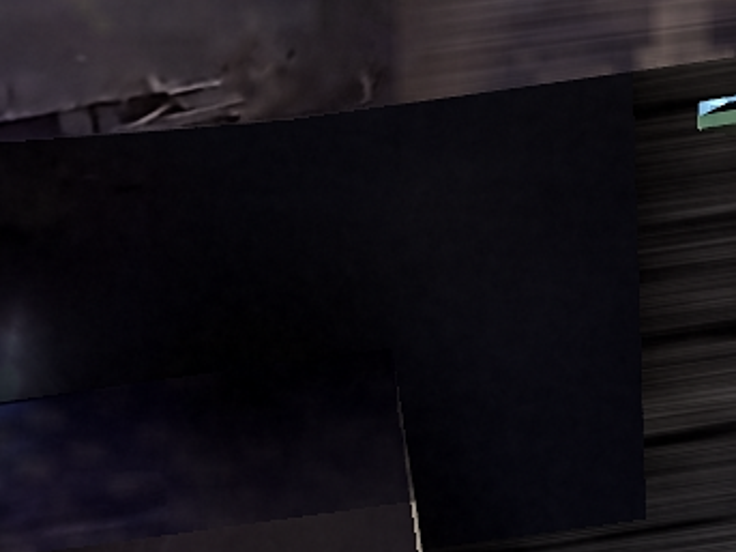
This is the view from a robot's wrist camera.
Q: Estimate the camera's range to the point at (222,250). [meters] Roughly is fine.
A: Its depth is about 1.78 meters.
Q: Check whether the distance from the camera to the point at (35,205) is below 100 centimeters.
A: no
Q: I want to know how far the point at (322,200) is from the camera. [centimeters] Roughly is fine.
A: I'd estimate 176 centimeters.
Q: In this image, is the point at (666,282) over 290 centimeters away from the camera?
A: no
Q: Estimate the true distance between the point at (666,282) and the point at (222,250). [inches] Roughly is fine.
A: About 20 inches.
